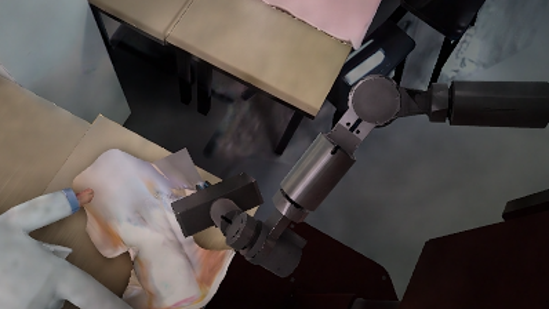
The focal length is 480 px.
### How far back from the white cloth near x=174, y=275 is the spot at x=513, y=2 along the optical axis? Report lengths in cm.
126.6

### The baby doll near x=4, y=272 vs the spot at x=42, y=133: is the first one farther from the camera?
no

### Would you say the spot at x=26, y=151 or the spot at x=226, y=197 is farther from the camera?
spot at x=26, y=151

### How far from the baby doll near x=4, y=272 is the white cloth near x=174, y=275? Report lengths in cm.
30.3

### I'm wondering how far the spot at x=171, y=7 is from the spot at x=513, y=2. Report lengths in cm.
175.5

